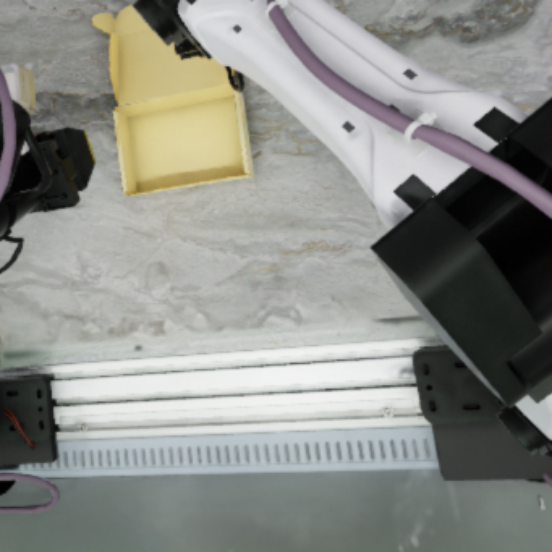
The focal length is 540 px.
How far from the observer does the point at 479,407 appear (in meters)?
0.626

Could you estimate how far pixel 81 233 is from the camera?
650 millimetres

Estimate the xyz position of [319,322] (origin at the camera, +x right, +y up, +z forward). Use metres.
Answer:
(0.039, -0.045, 0.649)

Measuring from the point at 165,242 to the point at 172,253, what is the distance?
0.016 m

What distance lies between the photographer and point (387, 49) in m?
0.238

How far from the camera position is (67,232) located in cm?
65.0

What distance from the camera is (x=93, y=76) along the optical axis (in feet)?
2.062

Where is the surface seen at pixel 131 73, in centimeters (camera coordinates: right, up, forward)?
(-17.4, 24.1, 59.8)

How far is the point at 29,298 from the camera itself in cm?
66.1

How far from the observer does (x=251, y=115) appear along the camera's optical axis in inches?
24.67

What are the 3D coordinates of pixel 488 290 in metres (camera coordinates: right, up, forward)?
(0.073, -0.002, 0.223)

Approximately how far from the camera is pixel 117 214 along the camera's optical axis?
64.5 cm

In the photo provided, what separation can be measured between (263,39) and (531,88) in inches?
17.94

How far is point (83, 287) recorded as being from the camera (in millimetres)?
657
